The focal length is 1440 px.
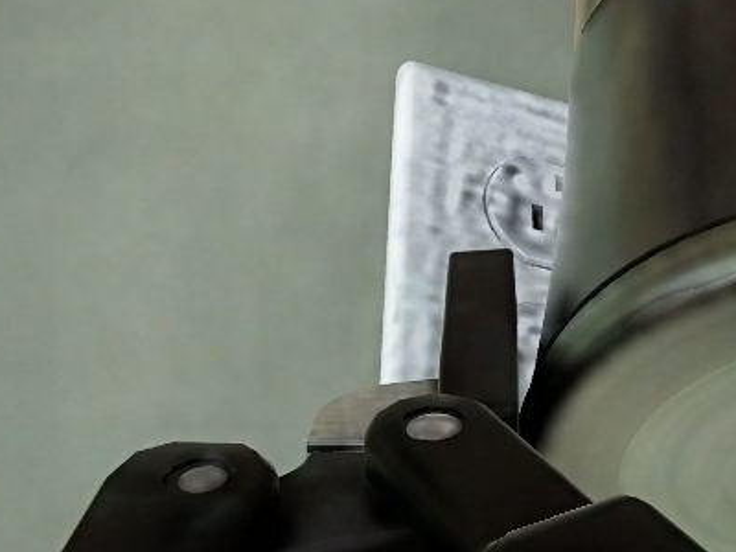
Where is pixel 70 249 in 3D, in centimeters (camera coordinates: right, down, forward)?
(-5.0, -0.4, 24.6)

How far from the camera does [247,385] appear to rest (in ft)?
0.782

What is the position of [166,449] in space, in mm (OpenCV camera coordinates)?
(-16, 14, 119)

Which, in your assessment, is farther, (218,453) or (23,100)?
(23,100)

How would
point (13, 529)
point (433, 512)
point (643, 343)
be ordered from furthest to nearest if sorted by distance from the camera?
point (13, 529) → point (643, 343) → point (433, 512)

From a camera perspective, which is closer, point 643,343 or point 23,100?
point 643,343

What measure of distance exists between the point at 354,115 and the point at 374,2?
0.038m

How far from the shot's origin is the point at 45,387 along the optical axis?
227 mm

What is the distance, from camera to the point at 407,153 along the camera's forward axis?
282 millimetres

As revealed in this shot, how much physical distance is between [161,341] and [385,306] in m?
0.042

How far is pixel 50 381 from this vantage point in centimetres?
22.8

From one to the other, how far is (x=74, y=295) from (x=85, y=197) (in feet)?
0.073

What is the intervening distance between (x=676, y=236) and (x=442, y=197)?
0.147 metres

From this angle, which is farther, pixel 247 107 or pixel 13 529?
pixel 247 107

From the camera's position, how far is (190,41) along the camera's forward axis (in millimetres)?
290

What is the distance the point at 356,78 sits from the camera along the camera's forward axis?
29.8 cm

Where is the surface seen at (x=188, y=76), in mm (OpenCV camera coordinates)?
(-35, -39, 283)

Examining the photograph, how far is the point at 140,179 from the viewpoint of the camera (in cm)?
26.2

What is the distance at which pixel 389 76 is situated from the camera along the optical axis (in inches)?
11.88

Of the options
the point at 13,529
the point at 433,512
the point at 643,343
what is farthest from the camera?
the point at 13,529

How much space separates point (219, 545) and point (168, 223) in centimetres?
15.5

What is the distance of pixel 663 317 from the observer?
126 mm
